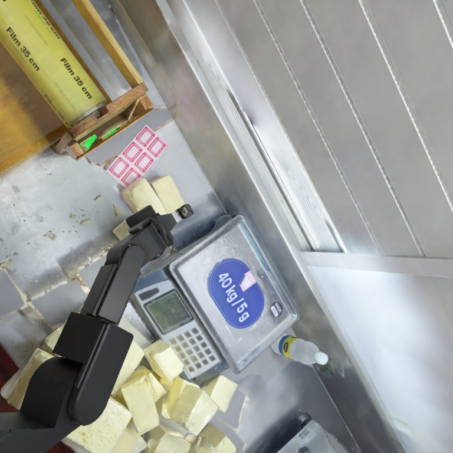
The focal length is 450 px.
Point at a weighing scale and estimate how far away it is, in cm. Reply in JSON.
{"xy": [230, 288], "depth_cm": 115.1}
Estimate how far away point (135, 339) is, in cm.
113.5
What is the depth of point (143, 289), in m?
1.11
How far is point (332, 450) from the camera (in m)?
1.24
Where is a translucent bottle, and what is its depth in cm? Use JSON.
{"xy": [305, 355], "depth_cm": 119.0}
